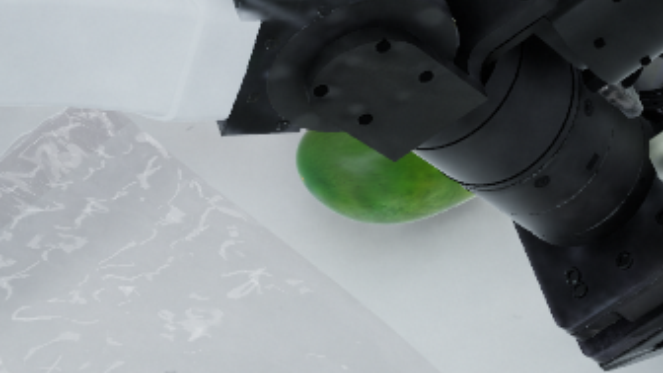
Is point (x=401, y=75) more in the foreground than point (x=6, y=137)? Reply YES or NO. -> YES
I'm trying to tell which is farther from the camera, point (x=14, y=16) or point (x=523, y=139). Tell me briefly. -> Comparing point (x=523, y=139) and point (x=14, y=16), the more distant object is point (x=523, y=139).
Taking depth into account, what's the distance between point (x=182, y=77) and point (x=249, y=121)? Tell me briefly. -> Going straight from point (x=182, y=77) to point (x=249, y=121) covers 3.1 cm.
How far away from the viewer does point (x=182, y=77) sit? Tell me briefly. -> Point (x=182, y=77) sits 54.2 cm from the camera.
From where this photo was taken, how far away is point (x=249, y=121)? Tell me briefly. -> The camera is separated from point (x=249, y=121) by 56.5 cm.
What's the depth of point (x=610, y=233) in this frame? Tell me briefly. -> In this image, the depth of point (x=610, y=233) is roughly 67.6 cm.
